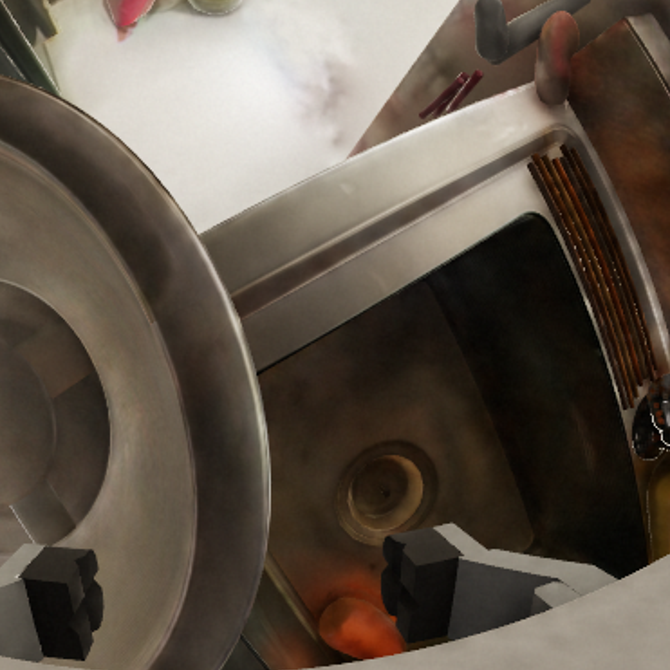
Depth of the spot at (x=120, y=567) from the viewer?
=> The range from the camera to the spot at (x=120, y=567) is 17.6 cm.
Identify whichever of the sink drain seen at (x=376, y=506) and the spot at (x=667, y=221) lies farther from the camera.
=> Measured from the camera, the farther of the sink drain seen at (x=376, y=506) and the spot at (x=667, y=221) is the sink drain seen at (x=376, y=506).
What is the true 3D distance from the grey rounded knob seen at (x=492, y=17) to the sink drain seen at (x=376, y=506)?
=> The Euclidean distance from the grey rounded knob seen at (x=492, y=17) to the sink drain seen at (x=376, y=506) measures 46.4 cm.
